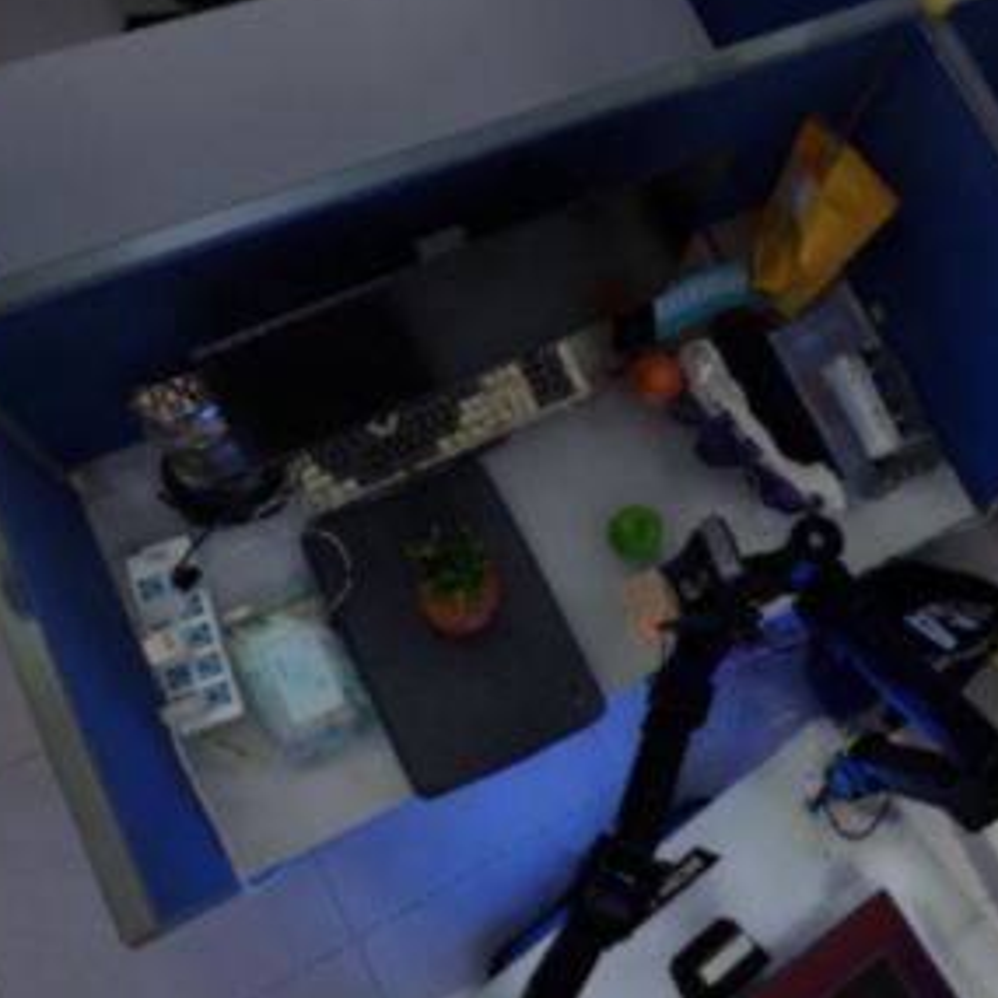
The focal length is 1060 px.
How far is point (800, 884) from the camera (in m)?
1.47
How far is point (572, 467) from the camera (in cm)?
157.6
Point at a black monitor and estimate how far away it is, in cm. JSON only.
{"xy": [253, 372], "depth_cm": 106.6}
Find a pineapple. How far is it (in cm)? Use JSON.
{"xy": [456, 597], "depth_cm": 131.0}
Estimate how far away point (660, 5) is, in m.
1.83
